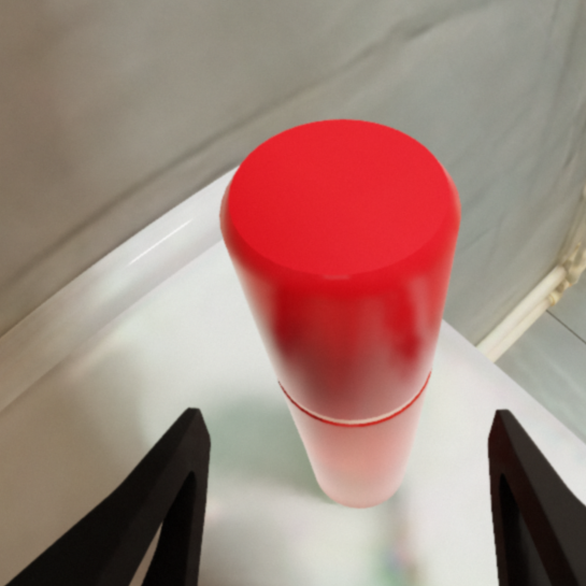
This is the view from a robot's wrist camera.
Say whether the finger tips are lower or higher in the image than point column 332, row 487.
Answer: In the image, the finger tips appear higher than point column 332, row 487.
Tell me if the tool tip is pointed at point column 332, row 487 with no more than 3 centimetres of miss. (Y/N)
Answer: N
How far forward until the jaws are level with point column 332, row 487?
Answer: Around 10 millimetres to go.
